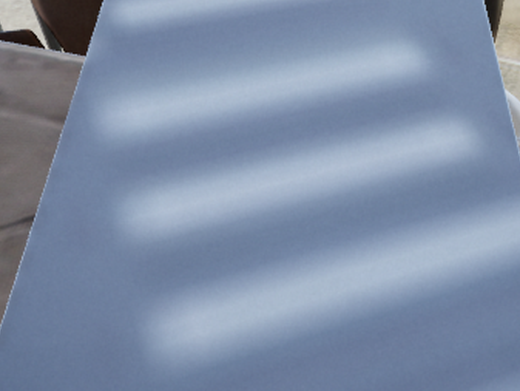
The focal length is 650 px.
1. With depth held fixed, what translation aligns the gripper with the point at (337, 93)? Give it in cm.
right 0 cm / up 3 cm
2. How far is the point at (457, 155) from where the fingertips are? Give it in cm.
about 3 cm
